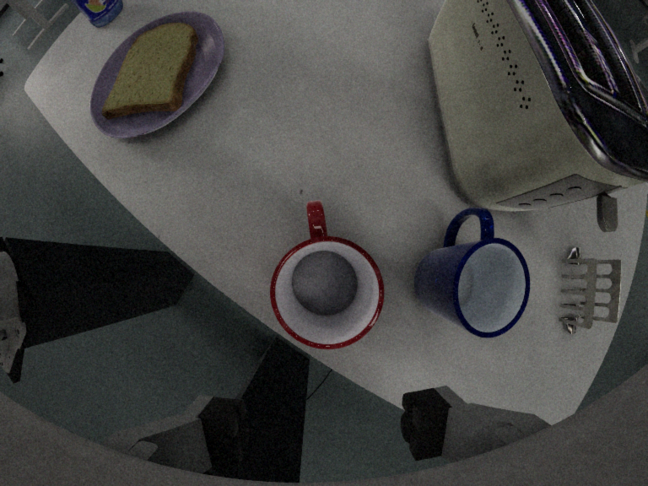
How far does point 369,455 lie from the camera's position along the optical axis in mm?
890

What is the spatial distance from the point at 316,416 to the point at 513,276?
37.29 inches

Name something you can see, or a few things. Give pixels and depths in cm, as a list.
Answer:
- metal utensil (589, 290): 21.9 cm
- red mug (320, 289): 26.3 cm
- blue mug (454, 278): 17.9 cm

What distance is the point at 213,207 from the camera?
27.4 cm

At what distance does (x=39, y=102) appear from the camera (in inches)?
11.02

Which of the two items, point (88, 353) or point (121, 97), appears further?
point (88, 353)

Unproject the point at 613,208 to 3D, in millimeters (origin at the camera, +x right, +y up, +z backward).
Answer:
(238, 28, -142)

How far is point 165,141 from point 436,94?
32.0 centimetres

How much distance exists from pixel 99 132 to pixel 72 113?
0.322 ft

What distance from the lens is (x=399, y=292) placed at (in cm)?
27.2

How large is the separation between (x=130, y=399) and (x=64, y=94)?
1.171 m

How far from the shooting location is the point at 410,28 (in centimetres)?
29.5

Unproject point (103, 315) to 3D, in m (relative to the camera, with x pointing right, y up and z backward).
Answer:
(-0.506, -0.166, -0.493)

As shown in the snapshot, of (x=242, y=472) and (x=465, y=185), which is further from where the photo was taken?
(x=242, y=472)

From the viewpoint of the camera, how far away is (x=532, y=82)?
12.0cm

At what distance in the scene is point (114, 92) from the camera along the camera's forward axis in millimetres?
247

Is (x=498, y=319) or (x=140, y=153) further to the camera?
(x=140, y=153)

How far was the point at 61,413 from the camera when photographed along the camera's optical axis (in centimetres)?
85.2
